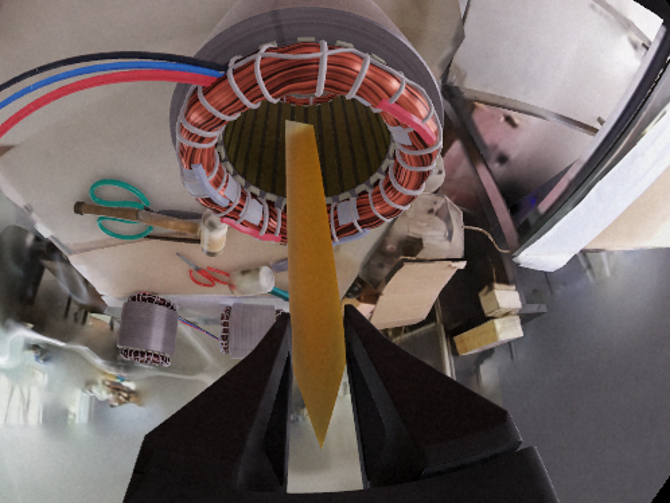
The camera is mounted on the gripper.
- Tell me how far into the scene the amber wedge stick located at 311,217 sits, measured from the camera. Round it. Reply in plain English.
- Looking through the camera, the amber wedge stick located at 311,217 is about 5 inches away.
- Tell me how far into the scene the white sheet located at 619,182 sits, measured from the camera. Round it. Reply in plain English.
- Looking through the camera, the white sheet located at 619,182 is about 14 inches away.
- Tell me how far into the scene the upright stator located at 156,326 sits, measured from the camera. Round it. Reply in plain English.
- Looking through the camera, the upright stator located at 156,326 is about 25 inches away.
- Tell me how far into the scene the spot at 194,281 sits, measured from the camera. Round it. Reply in plain English.
- Looking through the camera, the spot at 194,281 is about 23 inches away.
